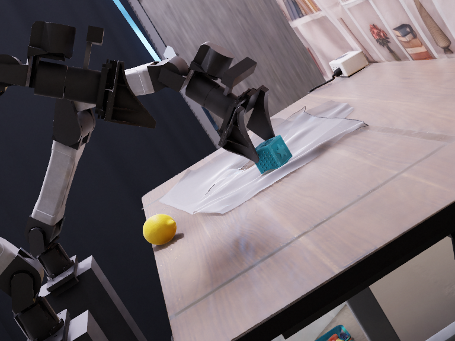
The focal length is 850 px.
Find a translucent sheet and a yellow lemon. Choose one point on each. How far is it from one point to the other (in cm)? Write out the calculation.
Translucent sheet: pixel (316, 125), depth ≈ 194.0 cm
Yellow lemon: pixel (159, 231), depth ≈ 165.2 cm
Difference in the image plane ≈ 40.0 cm
Depth difference = 194.0 - 165.2 = 28.8 cm
Total distance = sqrt(difference in the image plane^2 + depth difference^2) = sqrt(40.0^2 + 28.8^2) = 49.3 cm
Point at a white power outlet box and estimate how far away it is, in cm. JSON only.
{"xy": [352, 60], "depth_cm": 232.5}
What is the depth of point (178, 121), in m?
3.586
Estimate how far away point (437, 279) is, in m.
3.055
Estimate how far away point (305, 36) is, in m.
2.618
